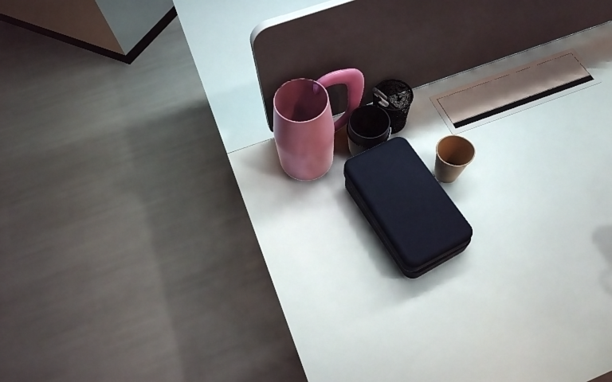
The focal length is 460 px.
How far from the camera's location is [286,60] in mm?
871

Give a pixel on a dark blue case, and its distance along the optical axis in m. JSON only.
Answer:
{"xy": [421, 210], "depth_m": 0.894}

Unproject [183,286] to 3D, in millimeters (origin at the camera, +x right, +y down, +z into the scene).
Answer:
(-450, 350, 1709)

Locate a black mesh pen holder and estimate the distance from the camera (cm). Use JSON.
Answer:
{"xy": [395, 125], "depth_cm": 108.8}

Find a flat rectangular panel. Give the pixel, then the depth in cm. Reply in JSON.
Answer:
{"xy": [513, 88], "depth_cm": 112.0}

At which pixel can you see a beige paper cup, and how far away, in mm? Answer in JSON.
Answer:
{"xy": [453, 163], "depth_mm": 1027}

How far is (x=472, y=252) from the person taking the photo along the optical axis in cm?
94.0

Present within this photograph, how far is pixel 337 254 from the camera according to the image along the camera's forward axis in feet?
3.129

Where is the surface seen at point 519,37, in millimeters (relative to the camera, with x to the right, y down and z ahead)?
(503, -360, 1092)

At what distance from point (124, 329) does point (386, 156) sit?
47.47 inches

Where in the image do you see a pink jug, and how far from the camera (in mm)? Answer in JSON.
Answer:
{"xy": [315, 138], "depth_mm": 892}

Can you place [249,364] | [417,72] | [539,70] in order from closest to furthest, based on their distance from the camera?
[417,72] → [539,70] → [249,364]

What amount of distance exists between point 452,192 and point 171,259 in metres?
1.147

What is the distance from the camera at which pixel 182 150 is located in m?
1.984

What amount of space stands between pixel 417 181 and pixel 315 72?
29.6 cm

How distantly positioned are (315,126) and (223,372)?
1.056 m

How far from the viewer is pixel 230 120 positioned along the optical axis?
1.121 metres

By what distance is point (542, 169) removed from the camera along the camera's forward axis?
1.018 m

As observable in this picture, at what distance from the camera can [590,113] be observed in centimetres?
107.8

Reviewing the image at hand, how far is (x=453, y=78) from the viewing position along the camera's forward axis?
1.146 meters

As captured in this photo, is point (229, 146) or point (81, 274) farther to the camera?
point (81, 274)

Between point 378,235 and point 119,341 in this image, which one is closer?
point 378,235
